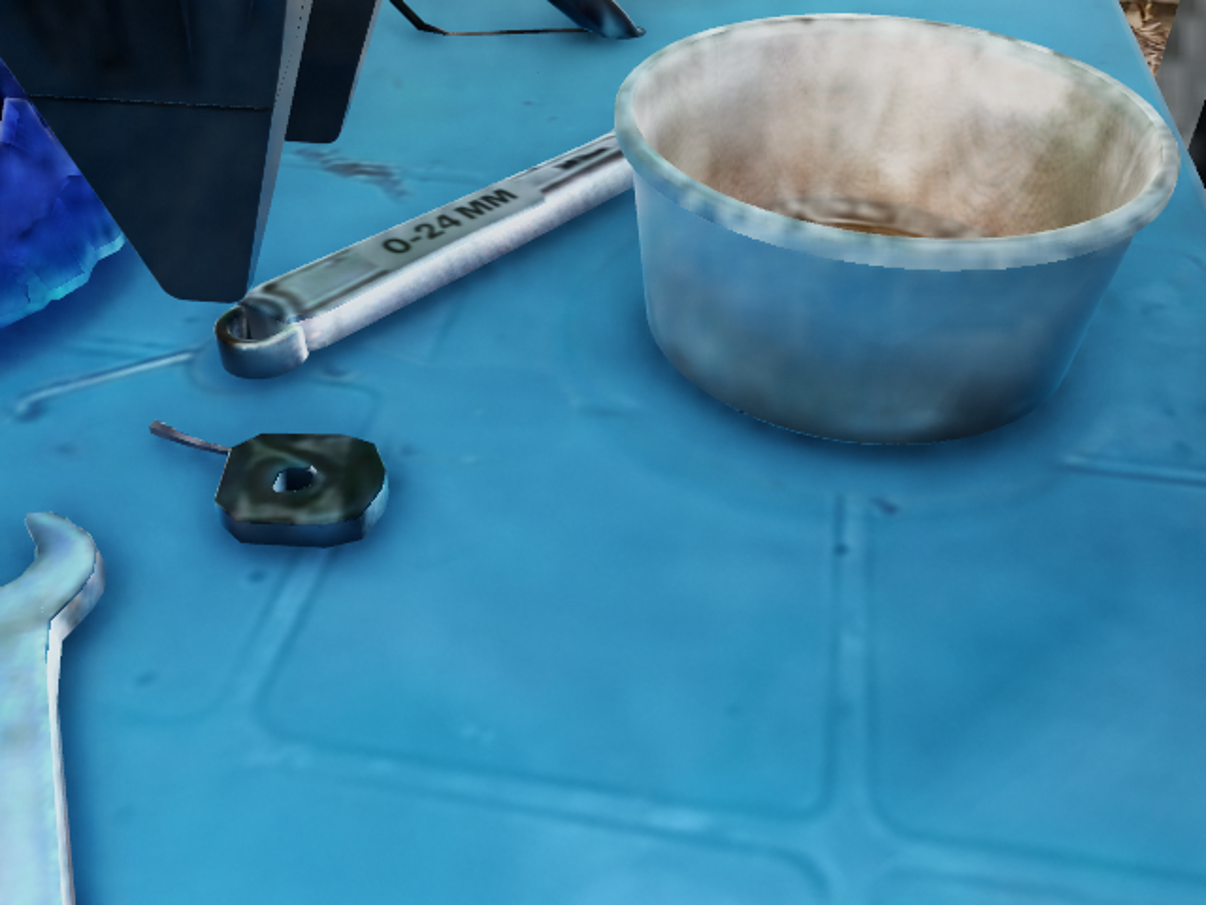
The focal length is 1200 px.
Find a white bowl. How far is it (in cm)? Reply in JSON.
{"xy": [796, 281], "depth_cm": 21.5}
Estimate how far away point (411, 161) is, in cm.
33.4
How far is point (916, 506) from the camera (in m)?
0.227
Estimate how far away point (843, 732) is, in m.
0.186
